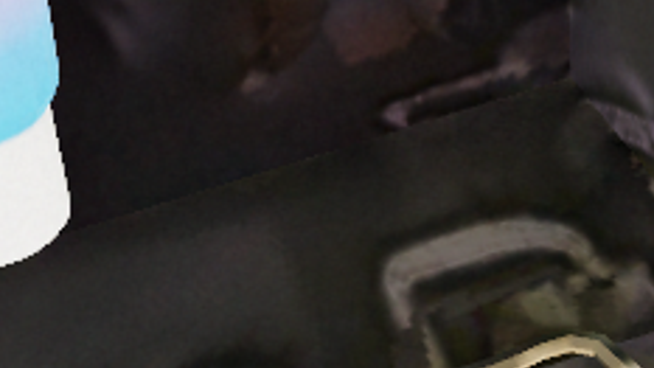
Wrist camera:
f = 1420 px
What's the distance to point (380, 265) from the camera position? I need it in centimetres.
21.4 centimetres
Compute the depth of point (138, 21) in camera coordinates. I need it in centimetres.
20.4 centimetres
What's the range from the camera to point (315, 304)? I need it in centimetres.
20.9 centimetres
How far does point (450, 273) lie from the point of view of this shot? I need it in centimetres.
21.0 centimetres
